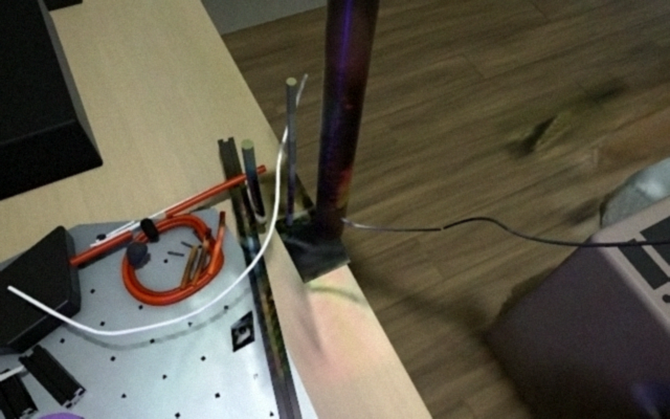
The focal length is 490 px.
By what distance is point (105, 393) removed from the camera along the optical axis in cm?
47.7

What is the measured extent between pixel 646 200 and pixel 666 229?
0.634 meters

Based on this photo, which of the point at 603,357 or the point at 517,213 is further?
the point at 517,213

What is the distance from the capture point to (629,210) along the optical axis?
1.430 m

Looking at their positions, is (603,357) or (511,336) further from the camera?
(511,336)

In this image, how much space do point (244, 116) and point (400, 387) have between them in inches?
15.77

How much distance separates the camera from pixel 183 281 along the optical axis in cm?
51.9

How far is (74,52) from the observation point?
0.720 m

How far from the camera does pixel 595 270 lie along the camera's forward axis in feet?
2.833

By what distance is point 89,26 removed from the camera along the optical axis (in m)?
0.749

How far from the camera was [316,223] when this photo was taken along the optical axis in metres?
0.569

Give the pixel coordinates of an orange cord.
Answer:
[209,244]

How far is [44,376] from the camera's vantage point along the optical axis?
463 millimetres

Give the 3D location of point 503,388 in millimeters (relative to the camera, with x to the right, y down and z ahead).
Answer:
(437, 464, 1287)

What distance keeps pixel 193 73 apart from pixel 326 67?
0.412m

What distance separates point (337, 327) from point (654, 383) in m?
0.637

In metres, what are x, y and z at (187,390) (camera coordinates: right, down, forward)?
(-0.144, 0.176, 0.483)

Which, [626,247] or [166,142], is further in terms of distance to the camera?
[626,247]
